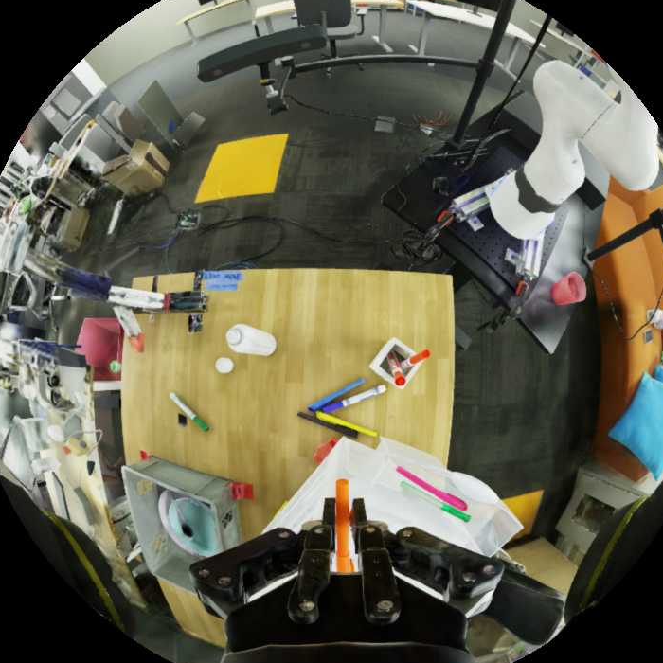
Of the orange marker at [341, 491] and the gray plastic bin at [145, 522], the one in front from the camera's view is the orange marker.
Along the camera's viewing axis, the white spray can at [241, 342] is 40.5 cm out.
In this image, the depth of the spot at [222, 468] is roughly 53.4 cm.
